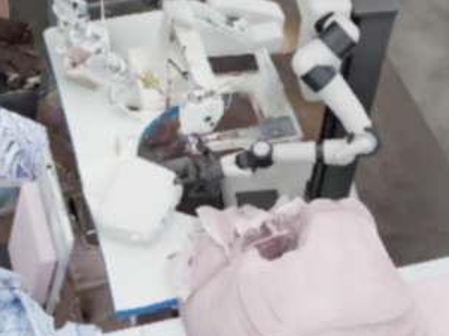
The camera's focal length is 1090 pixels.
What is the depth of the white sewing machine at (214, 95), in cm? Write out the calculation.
Actual span ≈ 47.8 cm
Endpoints: (199, 1), (223, 148)
Apparent span = √((223 - 199)² + (148 - 1)²) = 149 px
Distance from the camera = focal length · actual span / apparent span = 1090 · 47.8 / 149 = 349.7 cm
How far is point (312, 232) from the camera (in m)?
2.766
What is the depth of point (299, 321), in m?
2.635
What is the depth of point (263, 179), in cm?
393.2
